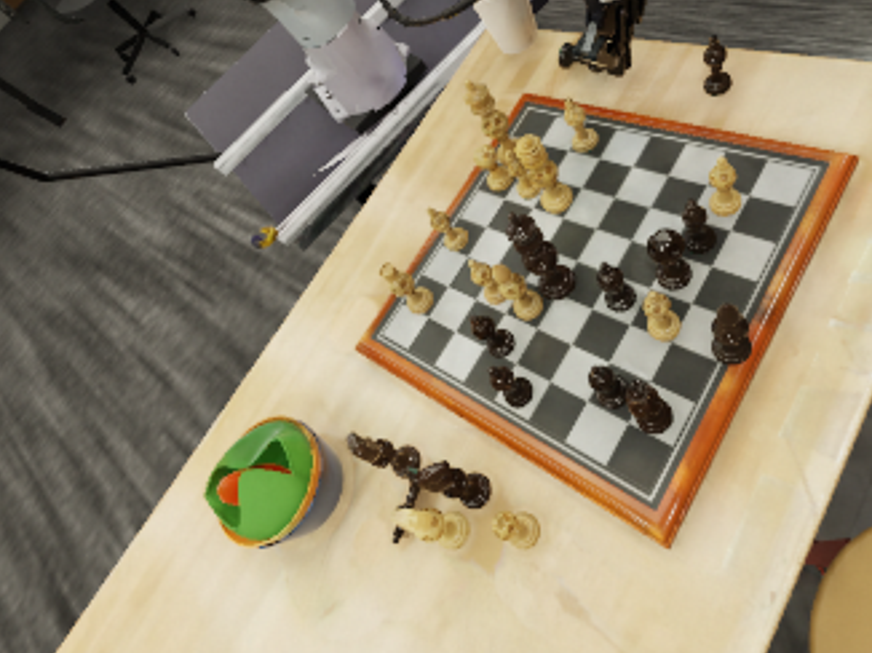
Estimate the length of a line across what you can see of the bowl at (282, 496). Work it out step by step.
Actual size ~ 11.8 cm
Edges: (222, 523), (307, 437)
Apparent size = sqrt((307 - 222)**2 + (523 - 437)**2) = 121 px
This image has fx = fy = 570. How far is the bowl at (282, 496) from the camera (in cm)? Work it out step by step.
Distance from the camera = focal length * actual size / apparent size = 570 * 11.8 / 121 = 55.6 cm
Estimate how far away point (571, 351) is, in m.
0.526
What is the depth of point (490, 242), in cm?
62.2
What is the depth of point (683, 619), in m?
0.418
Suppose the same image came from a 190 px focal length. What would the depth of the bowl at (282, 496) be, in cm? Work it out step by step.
Distance from the camera = focal length * actual size / apparent size = 190 * 11.8 / 121 = 18.5 cm
